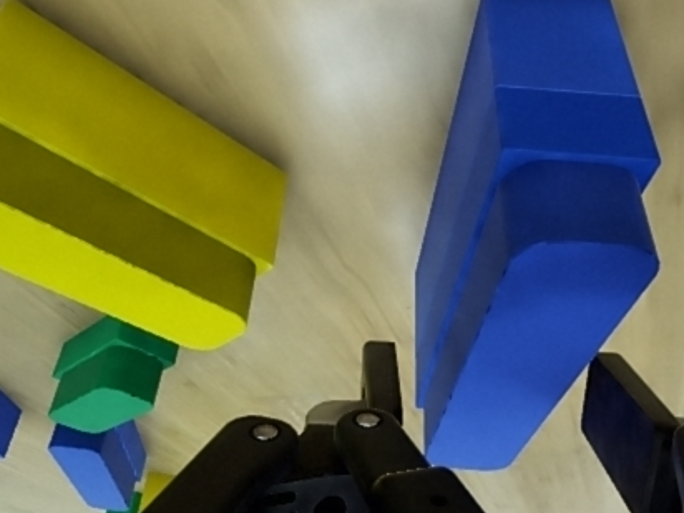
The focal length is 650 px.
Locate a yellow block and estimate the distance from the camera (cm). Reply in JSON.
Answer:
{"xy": [185, 201], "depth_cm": 18.2}

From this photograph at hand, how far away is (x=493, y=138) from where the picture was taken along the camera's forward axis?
5.27 inches

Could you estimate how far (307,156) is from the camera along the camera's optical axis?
0.211 metres

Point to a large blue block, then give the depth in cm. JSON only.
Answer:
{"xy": [533, 29], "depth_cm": 14.9}

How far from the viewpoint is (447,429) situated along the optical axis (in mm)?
187

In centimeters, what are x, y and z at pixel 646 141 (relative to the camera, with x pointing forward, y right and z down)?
(12.8, 6.0, -2.3)

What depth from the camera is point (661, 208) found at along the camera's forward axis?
0.220m

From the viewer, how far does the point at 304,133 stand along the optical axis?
20.3 cm

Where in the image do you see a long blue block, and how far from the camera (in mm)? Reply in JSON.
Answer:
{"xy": [540, 223], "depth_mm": 118}

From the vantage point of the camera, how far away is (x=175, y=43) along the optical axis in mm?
179

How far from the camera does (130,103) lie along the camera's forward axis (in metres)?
0.183

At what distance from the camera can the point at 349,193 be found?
224 millimetres
